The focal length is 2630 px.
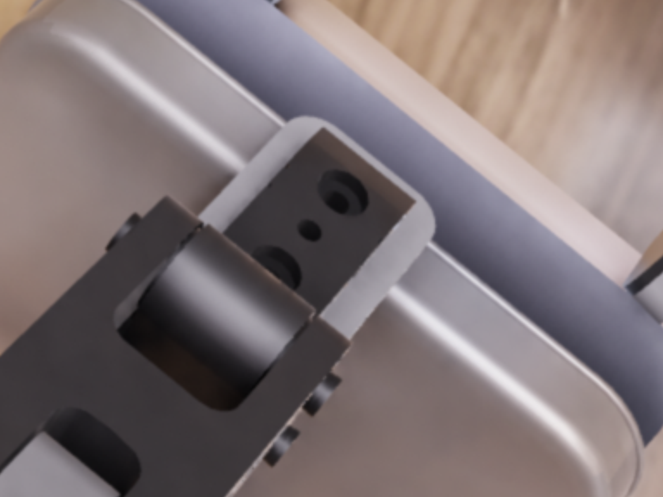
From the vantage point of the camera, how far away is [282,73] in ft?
1.114

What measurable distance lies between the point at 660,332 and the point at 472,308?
0.031 m

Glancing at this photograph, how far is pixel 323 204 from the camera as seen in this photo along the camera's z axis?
11.73 inches

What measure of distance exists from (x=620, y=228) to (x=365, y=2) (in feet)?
0.170

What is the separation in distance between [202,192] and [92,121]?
0.65 inches

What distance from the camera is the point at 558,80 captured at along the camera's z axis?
0.404 metres

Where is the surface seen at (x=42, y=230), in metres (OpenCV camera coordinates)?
(-0.037, -0.002, 0.337)

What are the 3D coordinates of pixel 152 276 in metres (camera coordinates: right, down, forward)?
(-0.018, 0.003, 0.261)

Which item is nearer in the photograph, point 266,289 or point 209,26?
point 266,289

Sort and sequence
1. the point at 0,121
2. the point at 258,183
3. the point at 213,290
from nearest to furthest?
1. the point at 213,290
2. the point at 258,183
3. the point at 0,121

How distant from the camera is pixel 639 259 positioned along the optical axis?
0.343m

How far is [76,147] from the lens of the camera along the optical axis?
0.326m

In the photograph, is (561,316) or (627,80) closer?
(561,316)

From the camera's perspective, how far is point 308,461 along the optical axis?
0.337 meters

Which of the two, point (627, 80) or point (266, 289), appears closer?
point (266, 289)

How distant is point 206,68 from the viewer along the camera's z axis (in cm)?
32.2

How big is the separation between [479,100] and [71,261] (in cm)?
8.8

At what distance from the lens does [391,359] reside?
1.048 feet

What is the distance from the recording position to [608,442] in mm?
317

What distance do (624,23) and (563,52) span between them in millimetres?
11

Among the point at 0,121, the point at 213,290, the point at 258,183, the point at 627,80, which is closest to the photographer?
the point at 213,290

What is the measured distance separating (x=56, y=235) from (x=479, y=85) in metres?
0.091

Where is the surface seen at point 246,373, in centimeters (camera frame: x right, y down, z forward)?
(-0.8, 1.2, 26.2)
